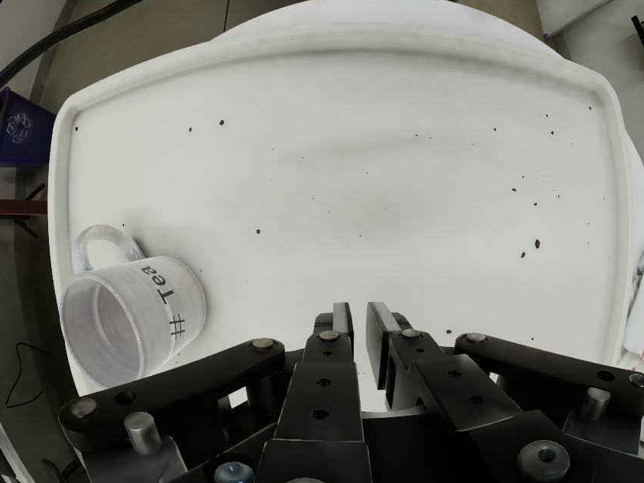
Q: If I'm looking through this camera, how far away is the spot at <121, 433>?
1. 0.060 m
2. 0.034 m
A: 2
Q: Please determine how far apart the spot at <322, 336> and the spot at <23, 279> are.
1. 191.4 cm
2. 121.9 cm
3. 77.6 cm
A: 1
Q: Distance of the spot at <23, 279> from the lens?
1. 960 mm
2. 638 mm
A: 1
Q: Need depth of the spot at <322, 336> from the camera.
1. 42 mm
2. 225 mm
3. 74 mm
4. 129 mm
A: 3
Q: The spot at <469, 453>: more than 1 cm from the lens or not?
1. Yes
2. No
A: 1
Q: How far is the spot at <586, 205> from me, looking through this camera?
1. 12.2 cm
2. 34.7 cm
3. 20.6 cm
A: 3
